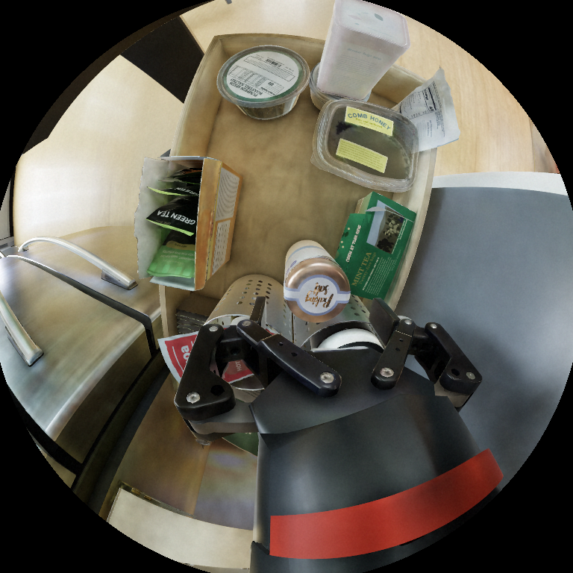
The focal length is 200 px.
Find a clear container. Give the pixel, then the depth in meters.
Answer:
(355, 132), 0.193 meters

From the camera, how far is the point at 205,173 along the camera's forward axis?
0.155 metres

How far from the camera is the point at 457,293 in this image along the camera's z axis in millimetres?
166

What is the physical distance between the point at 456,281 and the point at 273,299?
22.6 cm

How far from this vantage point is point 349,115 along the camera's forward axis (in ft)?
0.600

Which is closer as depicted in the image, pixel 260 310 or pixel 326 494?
pixel 326 494

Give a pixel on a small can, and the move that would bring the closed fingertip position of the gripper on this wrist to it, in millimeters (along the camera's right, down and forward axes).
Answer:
[310,300], offset (-5, 1, 21)

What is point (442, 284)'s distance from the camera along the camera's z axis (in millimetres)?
192

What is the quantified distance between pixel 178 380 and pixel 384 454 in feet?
0.845

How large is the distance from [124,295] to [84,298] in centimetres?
8.3

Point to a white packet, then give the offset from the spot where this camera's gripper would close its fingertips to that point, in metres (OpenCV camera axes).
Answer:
(426,116), offset (0.156, -0.235, -0.015)

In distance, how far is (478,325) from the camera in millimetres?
129

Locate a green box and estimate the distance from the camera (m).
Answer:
(371, 251), 0.226 m

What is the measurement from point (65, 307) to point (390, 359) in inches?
16.69

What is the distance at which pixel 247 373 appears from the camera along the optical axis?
24.3cm

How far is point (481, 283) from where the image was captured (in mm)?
134

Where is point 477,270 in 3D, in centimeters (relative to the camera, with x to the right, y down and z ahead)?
(19.2, -1.6, 14.2)

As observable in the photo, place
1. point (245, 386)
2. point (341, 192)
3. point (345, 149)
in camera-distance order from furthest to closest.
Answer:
1. point (341, 192)
2. point (245, 386)
3. point (345, 149)

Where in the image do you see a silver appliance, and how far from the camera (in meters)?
(85,350), 0.161 meters

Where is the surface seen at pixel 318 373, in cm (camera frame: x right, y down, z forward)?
(1.2, 3.3, 7.1)

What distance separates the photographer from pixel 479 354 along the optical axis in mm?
120

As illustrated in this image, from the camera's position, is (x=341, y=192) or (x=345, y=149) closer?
(x=345, y=149)
